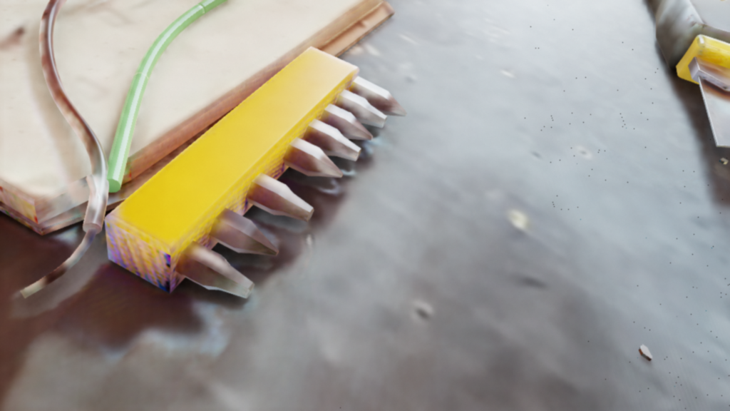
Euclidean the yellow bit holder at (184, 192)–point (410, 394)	2.1 inches
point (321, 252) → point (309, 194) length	0.7 inches
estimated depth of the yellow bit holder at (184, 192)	4.1 inches
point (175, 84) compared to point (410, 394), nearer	point (410, 394)
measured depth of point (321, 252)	4.6 inches
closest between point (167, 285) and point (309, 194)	point (167, 285)
